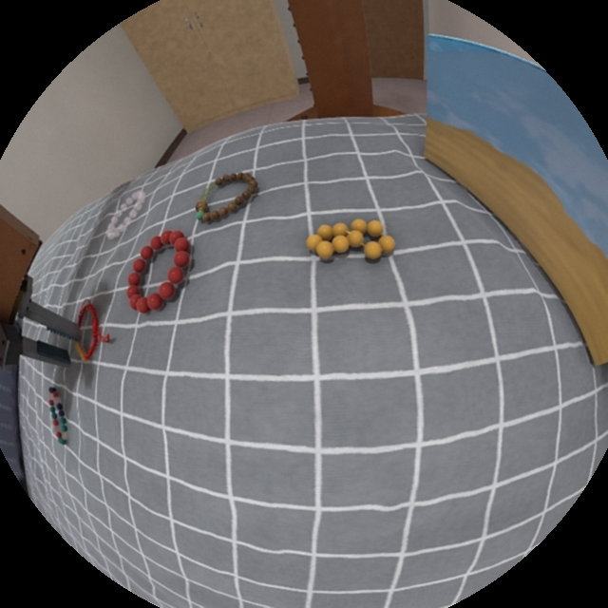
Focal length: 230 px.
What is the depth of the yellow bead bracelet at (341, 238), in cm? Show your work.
Actual span ~ 5.3 cm
Edges: (307, 238), (394, 239)
Span in pixels = sqrt((394 - 307)**2 + (239 - 238)**2) = 87 px
Distance = focal length * actual span / span in pixels = 230 * 5.3 / 87 = 14.0 cm
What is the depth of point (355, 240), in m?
0.134
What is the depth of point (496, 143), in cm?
8.8
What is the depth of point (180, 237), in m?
0.168
